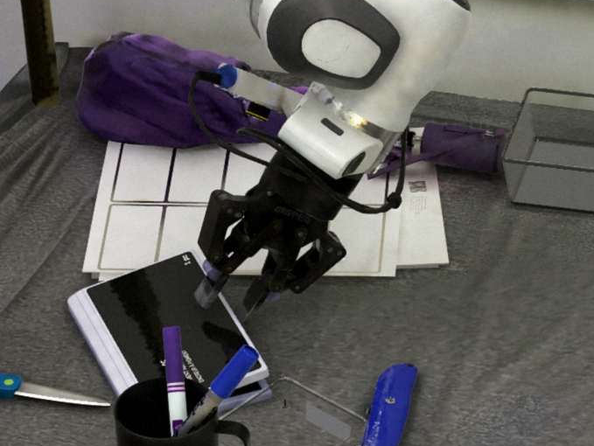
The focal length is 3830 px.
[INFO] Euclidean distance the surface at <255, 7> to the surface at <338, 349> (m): 0.3
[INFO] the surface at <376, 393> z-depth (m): 3.3
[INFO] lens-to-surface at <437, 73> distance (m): 3.2
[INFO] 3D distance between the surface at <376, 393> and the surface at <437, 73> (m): 0.3
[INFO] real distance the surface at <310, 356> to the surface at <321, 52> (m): 0.3
